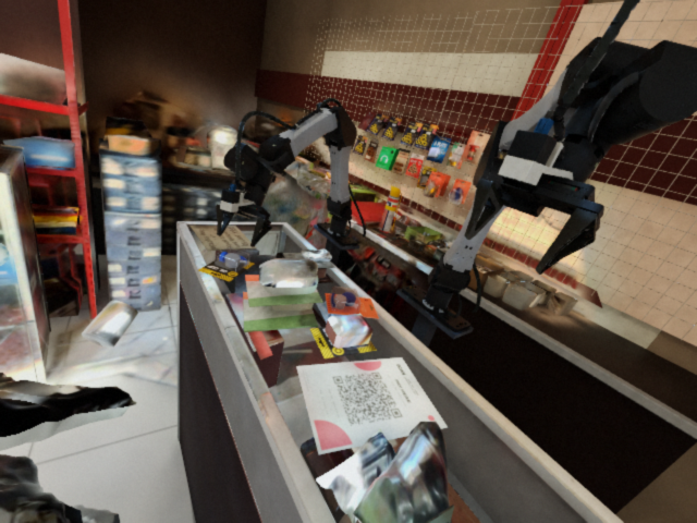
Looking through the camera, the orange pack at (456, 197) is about 149.6 cm away.
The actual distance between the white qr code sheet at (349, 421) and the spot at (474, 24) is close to 179.6 cm.
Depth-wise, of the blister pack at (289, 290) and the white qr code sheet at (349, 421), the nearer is the white qr code sheet.
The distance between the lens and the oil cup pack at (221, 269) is 74.6 cm.
